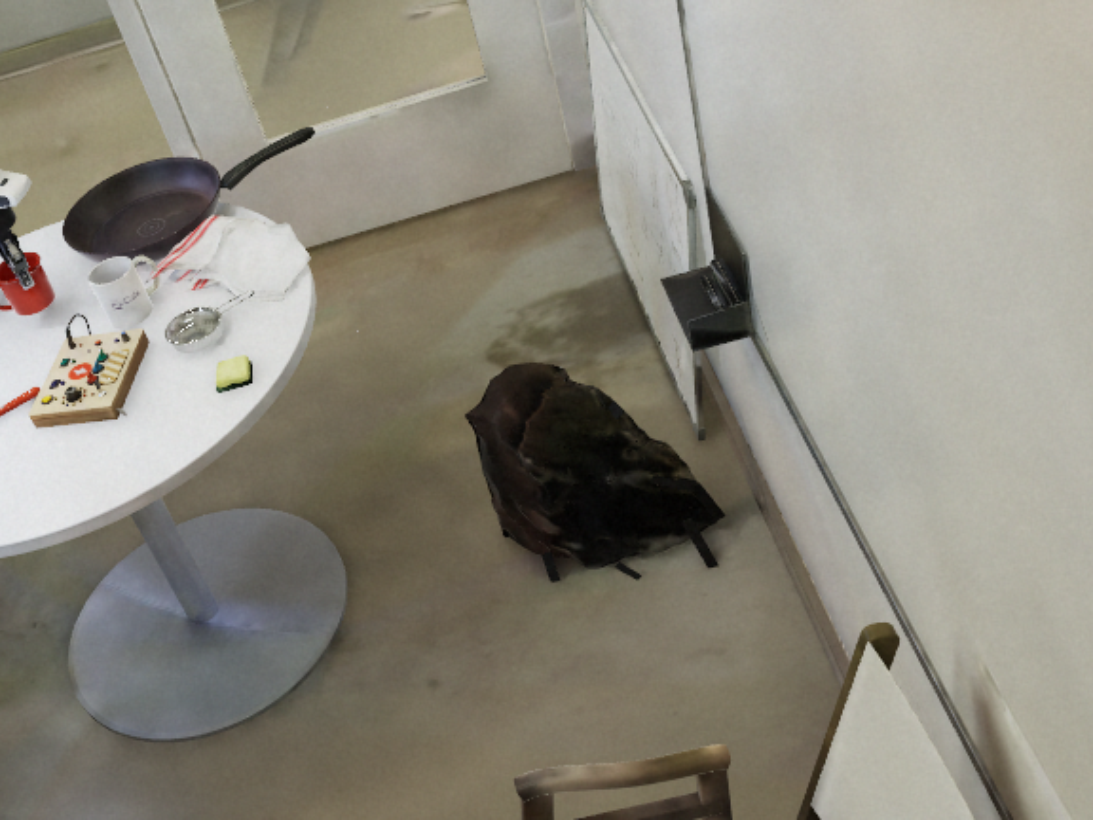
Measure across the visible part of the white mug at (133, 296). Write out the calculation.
Physical size ≈ 12.1 cm
Endpoints: (113, 256), (145, 318)
Apparent size = √((145 - 113)² + (318 - 256)²) = 70 px
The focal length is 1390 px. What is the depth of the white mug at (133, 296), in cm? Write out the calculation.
Depth = focal length · physical size / apparent size = 1390 · 12.1 / 70 = 240.3 cm
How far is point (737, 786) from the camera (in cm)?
226.5
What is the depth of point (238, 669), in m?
2.716
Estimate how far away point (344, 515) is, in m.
2.994
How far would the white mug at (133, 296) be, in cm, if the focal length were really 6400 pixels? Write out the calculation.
Depth = focal length · physical size / apparent size = 6400 · 12.1 / 70 = 1106.3 cm
